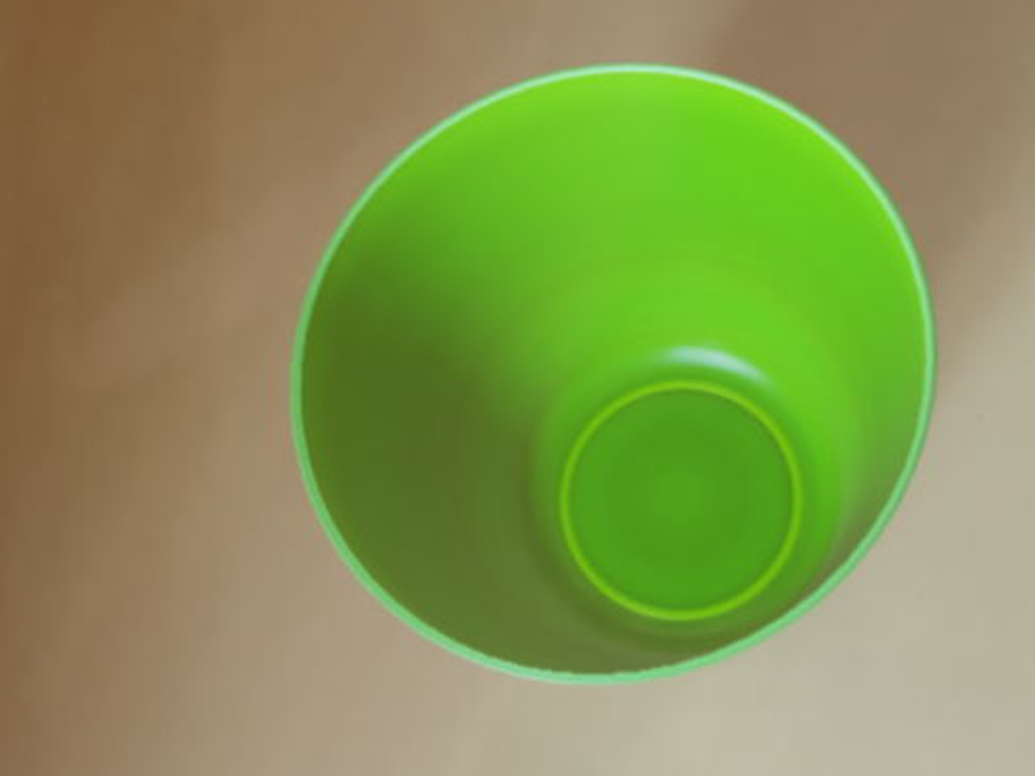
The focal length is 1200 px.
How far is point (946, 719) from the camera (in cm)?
19.8
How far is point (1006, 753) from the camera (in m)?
0.195
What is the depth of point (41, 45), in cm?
29.0
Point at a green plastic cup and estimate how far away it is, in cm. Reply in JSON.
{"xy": [544, 333], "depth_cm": 20.8}
